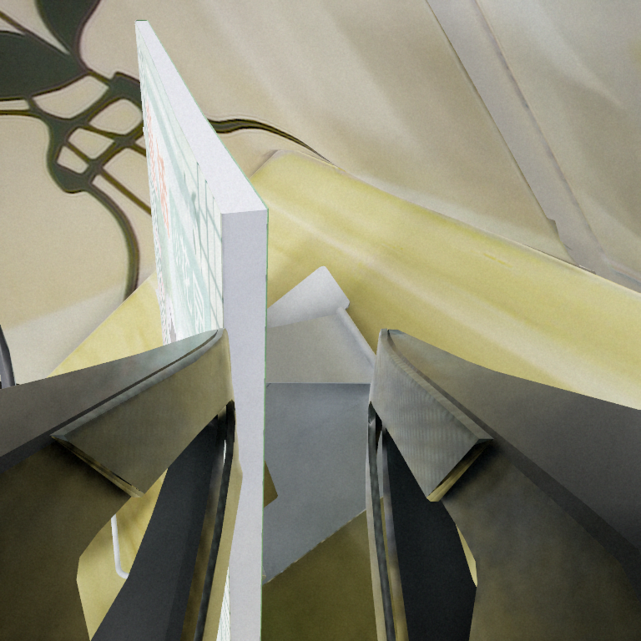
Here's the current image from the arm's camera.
Estimate how far from the lens pixel (324, 331) is.
Options: 18.2 cm | 44.3 cm | 28.4 cm | 11.6 cm
44.3 cm
Need the closer of pixel (251, 40) and pixel (69, 186) to the camera.
Options: pixel (69, 186) | pixel (251, 40)
pixel (251, 40)
Please give distance of pixel (389, 462) from pixel (69, 186).
Options: 58.4 cm | 83.9 cm
58.4 cm
What's the depth of pixel (579, 241) in this frame?
Options: 39.2 cm | 61.5 cm
39.2 cm
